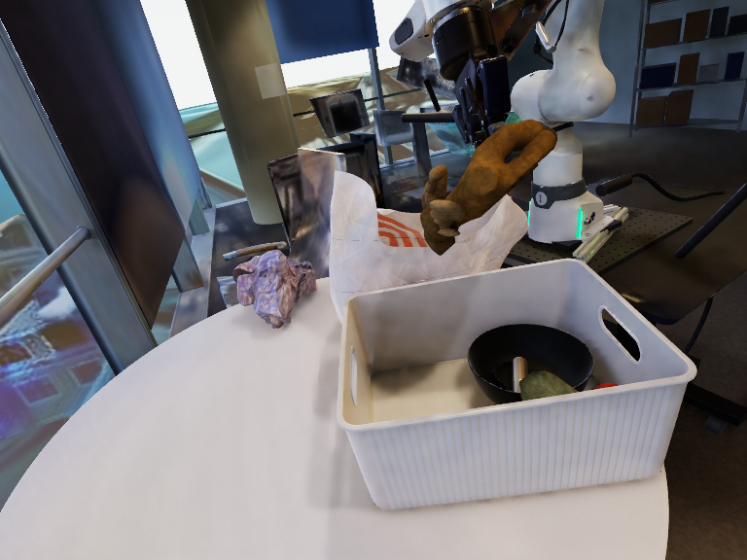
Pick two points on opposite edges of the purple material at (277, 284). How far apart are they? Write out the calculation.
Real size ≈ 15.7 cm
Endpoints: (247, 261), (297, 300)
Size in the image = √((297 - 247)² + (300 - 261)²) = 63 px
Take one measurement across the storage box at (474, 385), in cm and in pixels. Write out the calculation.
Real size ≈ 39.2 cm
Endpoints: (336, 404), (687, 357)
Size in the image = √((687 - 336)² + (404 - 357)²) = 354 px
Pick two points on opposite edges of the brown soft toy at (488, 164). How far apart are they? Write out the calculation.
Real size ≈ 17.8 cm
Endpoints: (422, 226), (536, 120)
Size in the image = √((536 - 422)² + (226 - 120)²) = 156 px
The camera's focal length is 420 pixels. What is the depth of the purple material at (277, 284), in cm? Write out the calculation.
Distance from the camera = focal length · real size / size in the image = 420 · 15.7 / 63 = 104.7 cm
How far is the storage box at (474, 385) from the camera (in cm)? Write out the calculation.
Distance from the camera = focal length · real size / size in the image = 420 · 39.2 / 354 = 46.5 cm
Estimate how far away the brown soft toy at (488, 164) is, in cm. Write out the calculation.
Distance from the camera = focal length · real size / size in the image = 420 · 17.8 / 156 = 47.9 cm
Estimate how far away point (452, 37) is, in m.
0.500
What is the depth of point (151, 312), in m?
1.780
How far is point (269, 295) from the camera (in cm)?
96.3
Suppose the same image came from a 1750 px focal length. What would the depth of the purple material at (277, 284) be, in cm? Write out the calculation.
Distance from the camera = focal length · real size / size in the image = 1750 · 15.7 / 63 = 436.1 cm
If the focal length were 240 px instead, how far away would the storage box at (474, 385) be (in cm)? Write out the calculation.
Distance from the camera = focal length · real size / size in the image = 240 · 39.2 / 354 = 26.6 cm
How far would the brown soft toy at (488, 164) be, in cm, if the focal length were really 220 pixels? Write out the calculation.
Distance from the camera = focal length · real size / size in the image = 220 · 17.8 / 156 = 25.1 cm
